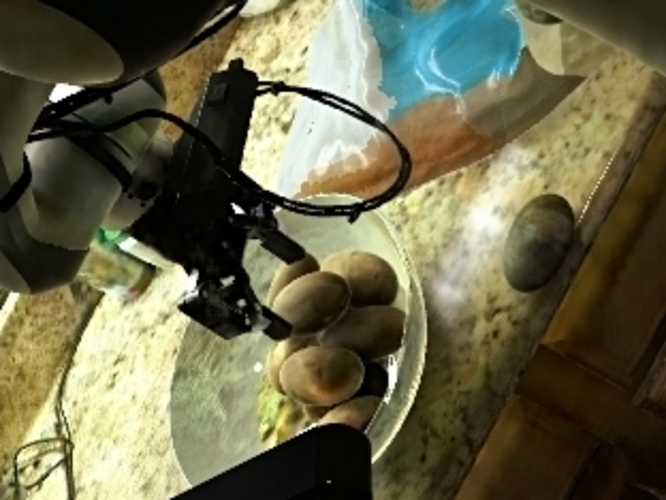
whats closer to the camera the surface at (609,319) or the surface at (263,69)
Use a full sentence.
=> Between the surface at (609,319) and the surface at (263,69), the one more in the foreground is the surface at (609,319).
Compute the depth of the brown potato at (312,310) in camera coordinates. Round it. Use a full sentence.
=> The estimated depth of the brown potato at (312,310) from the camera is 0.96 m.
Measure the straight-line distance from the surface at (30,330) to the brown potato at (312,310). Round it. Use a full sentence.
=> The real-world distance between the surface at (30,330) and the brown potato at (312,310) is approximately 0.55 m.
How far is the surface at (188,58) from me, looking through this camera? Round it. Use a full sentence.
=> The photo places the surface at (188,58) at a depth of 1.40 m.
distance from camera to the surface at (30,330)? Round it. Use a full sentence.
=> Looking through the camera, the surface at (30,330) is about 1.38 m away.
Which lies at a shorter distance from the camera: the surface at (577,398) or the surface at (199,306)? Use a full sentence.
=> The nearer to the camera, of the surface at (577,398) and the surface at (199,306), is the surface at (199,306).
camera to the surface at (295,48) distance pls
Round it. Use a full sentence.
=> The surface at (295,48) sits 1.32 m from the camera.
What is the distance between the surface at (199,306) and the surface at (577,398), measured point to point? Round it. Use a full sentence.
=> The actual distance between the surface at (199,306) and the surface at (577,398) is close to 0.39 m.
